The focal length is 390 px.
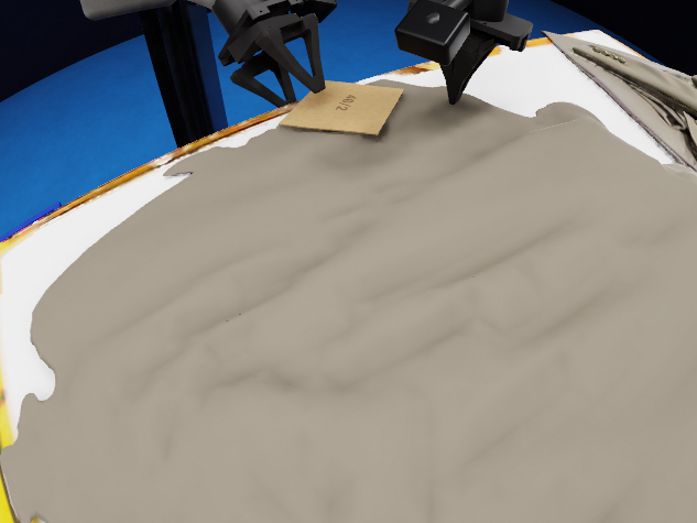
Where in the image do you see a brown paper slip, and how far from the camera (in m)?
(354, 102), 0.360 m

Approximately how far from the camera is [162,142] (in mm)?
1586

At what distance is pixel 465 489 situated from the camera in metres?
0.125

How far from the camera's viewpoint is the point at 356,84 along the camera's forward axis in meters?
0.391

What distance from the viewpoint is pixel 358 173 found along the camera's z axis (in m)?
0.281

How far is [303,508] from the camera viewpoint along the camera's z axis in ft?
0.427

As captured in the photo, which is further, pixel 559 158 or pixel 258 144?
pixel 258 144

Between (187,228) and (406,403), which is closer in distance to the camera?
(406,403)

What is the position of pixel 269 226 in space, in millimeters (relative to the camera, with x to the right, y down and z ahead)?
(-49, -22, 238)

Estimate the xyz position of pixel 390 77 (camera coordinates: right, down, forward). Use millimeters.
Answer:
(50, -208, 408)

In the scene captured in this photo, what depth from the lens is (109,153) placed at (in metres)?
1.546

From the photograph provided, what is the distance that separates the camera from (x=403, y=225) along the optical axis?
218 millimetres

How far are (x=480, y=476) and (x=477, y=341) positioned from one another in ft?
0.192

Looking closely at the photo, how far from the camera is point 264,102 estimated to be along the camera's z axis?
69.80 inches

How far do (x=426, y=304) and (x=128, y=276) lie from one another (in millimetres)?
178

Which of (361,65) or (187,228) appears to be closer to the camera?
(187,228)

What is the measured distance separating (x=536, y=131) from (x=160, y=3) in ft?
1.707

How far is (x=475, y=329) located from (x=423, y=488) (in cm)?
7.4
